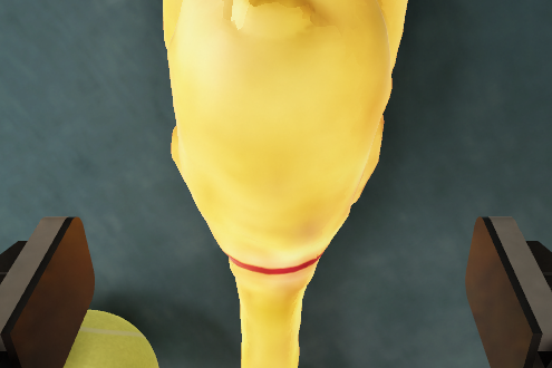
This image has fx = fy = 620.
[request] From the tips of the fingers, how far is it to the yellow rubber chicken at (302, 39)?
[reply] 4.9cm
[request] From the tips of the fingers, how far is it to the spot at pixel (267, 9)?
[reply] 5.5cm
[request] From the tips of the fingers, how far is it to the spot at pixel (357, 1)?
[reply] 6.8cm
